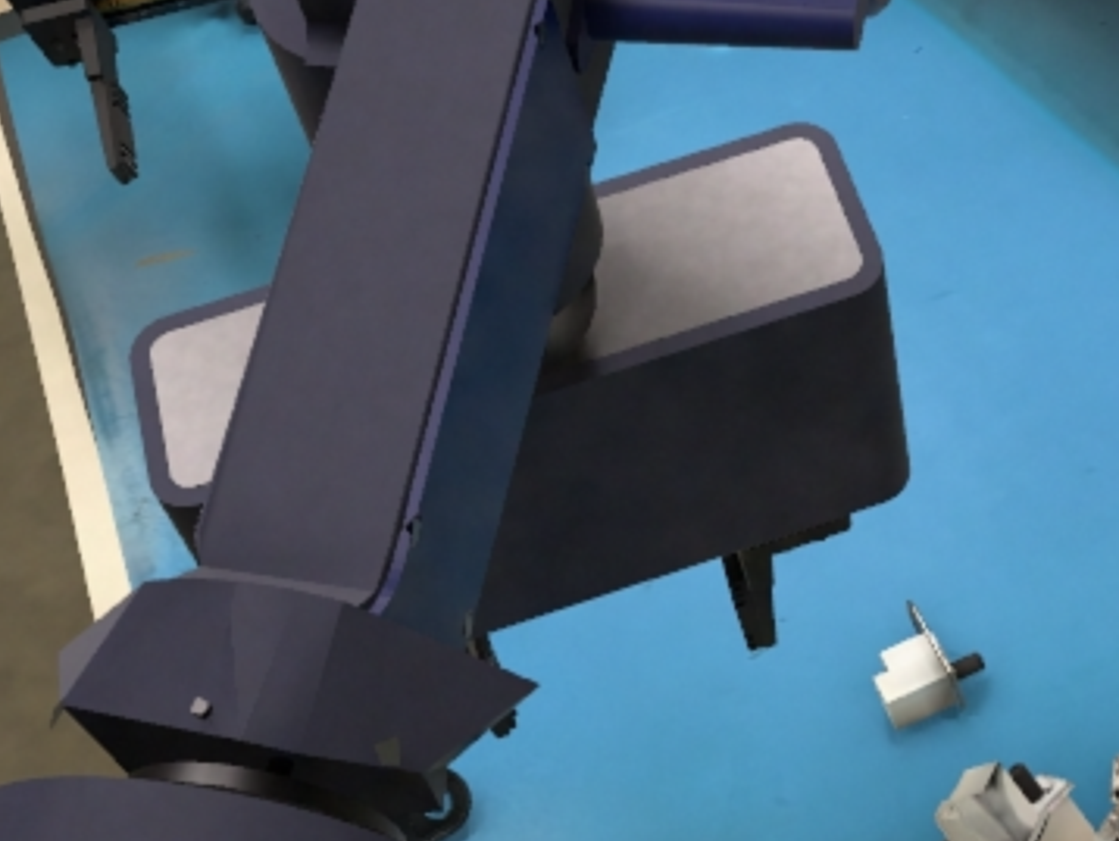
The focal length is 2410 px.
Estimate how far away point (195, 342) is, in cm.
48.5
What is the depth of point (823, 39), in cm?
34.1
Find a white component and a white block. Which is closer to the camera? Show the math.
White component: at (908, 667), depth ~ 72.1 cm
White block: at (973, 826), depth ~ 63.5 cm
Comparison: 63.5 < 72.1
Closer: white block
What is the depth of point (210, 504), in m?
0.290
